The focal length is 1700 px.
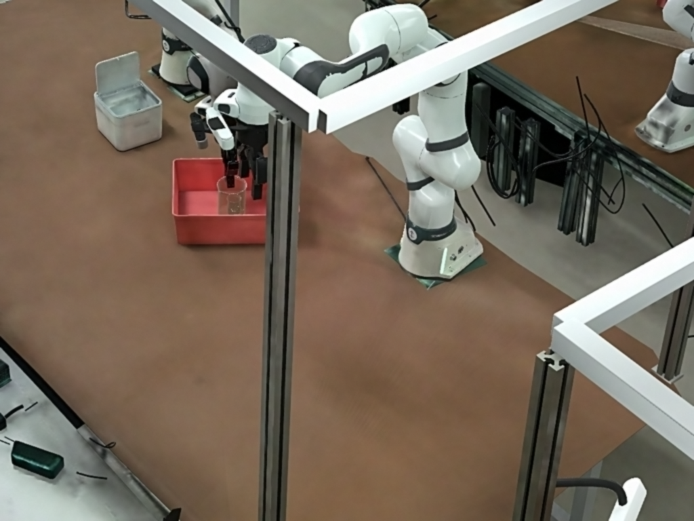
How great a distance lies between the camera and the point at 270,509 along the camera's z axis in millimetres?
3290

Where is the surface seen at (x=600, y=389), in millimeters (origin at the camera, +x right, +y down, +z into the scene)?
(596, 303, 4002)

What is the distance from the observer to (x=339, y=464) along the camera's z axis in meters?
3.784

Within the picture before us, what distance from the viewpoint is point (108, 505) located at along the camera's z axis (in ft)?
12.069

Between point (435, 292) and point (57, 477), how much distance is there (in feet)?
3.514

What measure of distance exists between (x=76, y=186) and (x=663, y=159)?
5.282 ft

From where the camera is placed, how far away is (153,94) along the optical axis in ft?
15.272

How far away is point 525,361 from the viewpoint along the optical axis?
13.338ft

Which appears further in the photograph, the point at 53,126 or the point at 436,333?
the point at 53,126

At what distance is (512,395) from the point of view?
3976mm

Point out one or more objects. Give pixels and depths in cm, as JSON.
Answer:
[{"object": "white bin", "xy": [121, 84], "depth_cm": 467.0}]

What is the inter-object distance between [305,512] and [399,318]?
0.675 metres

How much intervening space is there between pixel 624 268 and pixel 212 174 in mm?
1625

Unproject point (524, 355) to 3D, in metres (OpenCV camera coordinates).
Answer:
(0.426, 0.228, 4.082)

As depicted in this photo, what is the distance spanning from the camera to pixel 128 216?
14.546 ft

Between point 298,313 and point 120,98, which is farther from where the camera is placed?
point 120,98

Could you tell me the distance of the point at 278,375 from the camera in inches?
120.98

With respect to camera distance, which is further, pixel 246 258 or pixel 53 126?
pixel 53 126
